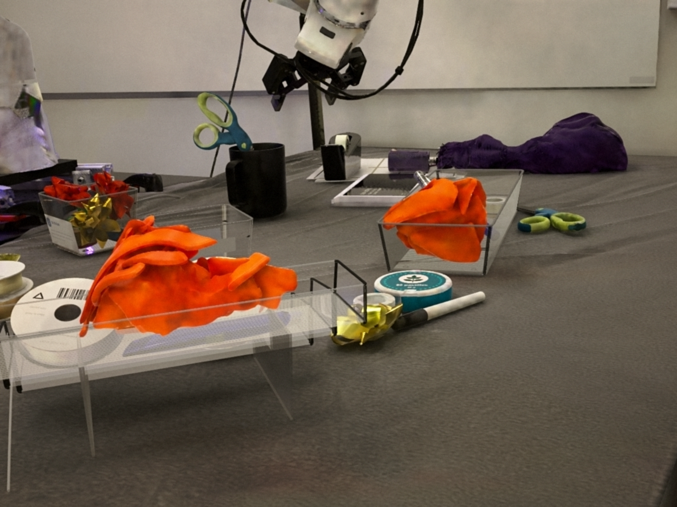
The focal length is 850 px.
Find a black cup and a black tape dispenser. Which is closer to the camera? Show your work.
Black cup: at (257, 195), depth ≈ 123.1 cm
Black tape dispenser: at (347, 162), depth ≈ 150.1 cm
Compare the depths: 123.1 < 150.1
Closer to the camera: black cup
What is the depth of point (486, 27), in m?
1.703
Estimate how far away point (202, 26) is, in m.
2.053
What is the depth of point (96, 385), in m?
0.697
